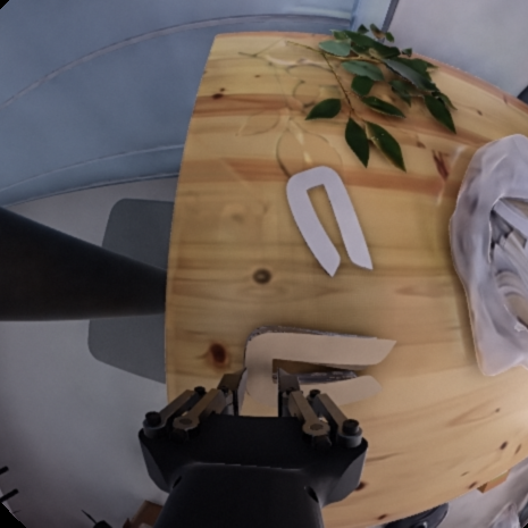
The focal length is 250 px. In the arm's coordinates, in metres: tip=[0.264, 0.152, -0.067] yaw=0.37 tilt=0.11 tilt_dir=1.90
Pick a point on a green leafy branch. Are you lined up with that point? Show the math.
Green leafy branch: at (395, 64)
Spot straight below the gripper: (263, 364)
Offset right in the picture ~ 0.191 m
Offset up in the picture ~ 0.393 m
Picture right, in the arm's axes = (cos(yaw), sin(yaw)) = (cos(0.37), sin(0.37)) = (0.932, 0.362)
Picture up, in the arm's axes = (-sin(yaw), cos(yaw)) = (-0.362, 0.932)
Move = offset right * picture right + offset up * picture up = 0.191 * (0.932, 0.362) + 0.393 * (-0.362, 0.932) = (0.036, 0.435) m
Goal = tip + move = (0.264, 0.152) + (0.036, 0.435) = (0.300, 0.587) m
Length of the move = sqrt(0.036**2 + 0.435**2) = 0.436 m
Lined up (within 0.02 m)? 0.436 >= 0.02, so no
